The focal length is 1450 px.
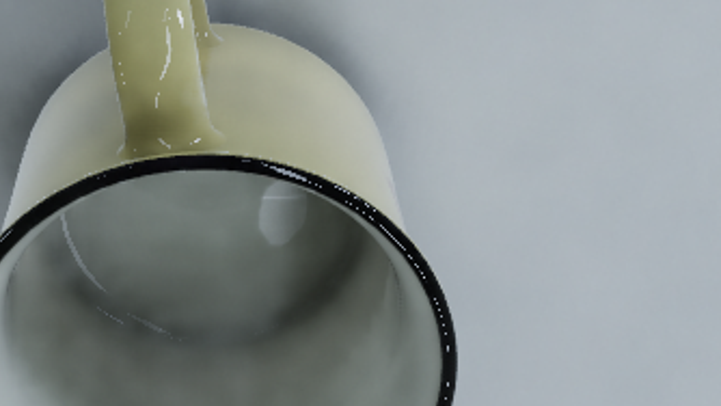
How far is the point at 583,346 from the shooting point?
0.381 meters

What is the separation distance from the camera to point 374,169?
297mm

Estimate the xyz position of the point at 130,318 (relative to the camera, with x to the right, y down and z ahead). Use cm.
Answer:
(-5.6, 2.8, 35.1)

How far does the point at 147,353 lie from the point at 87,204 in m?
0.039

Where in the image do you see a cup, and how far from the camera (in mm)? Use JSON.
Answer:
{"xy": [305, 342], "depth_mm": 346}

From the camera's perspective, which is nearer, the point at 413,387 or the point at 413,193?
the point at 413,387

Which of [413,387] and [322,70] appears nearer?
[413,387]

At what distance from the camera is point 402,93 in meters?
0.343

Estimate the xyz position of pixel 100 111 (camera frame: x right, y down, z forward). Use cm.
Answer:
(-5.2, -1.8, 29.0)

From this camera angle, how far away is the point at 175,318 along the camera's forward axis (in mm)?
354

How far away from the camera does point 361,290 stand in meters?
0.339

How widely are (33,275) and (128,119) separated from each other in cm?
7.8

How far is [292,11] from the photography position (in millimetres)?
331

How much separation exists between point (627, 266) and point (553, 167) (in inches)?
1.41

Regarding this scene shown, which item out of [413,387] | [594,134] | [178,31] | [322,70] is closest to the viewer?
[178,31]

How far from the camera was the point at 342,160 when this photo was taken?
0.925 feet

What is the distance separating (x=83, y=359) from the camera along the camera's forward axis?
12.97 inches

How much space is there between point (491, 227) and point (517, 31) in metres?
0.052
